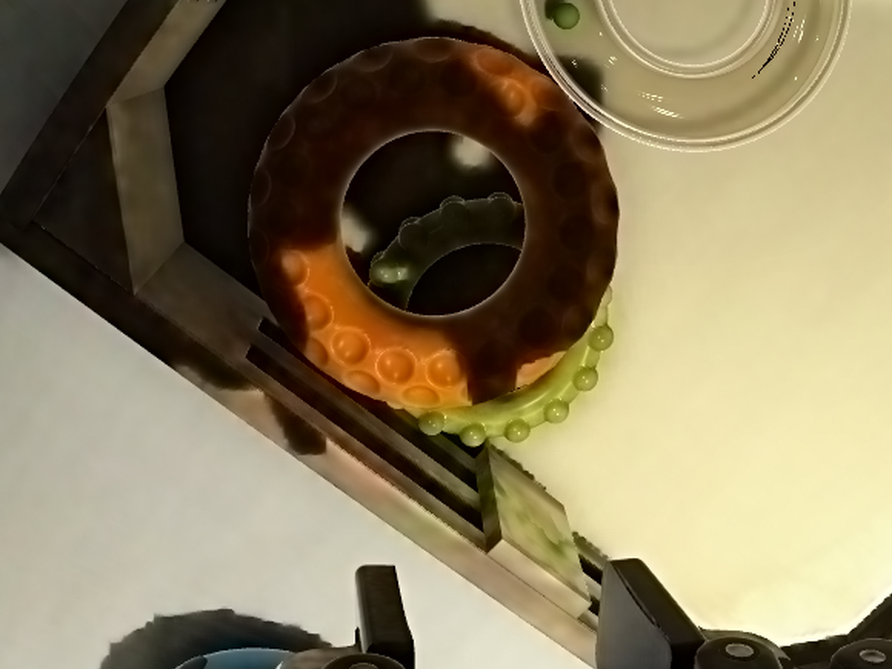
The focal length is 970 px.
Say the depth of the orange ring at 368,356. 22.5 centimeters
Looking at the picture, what's the actual width of the orange ring at 368,356? 8.6 centimeters
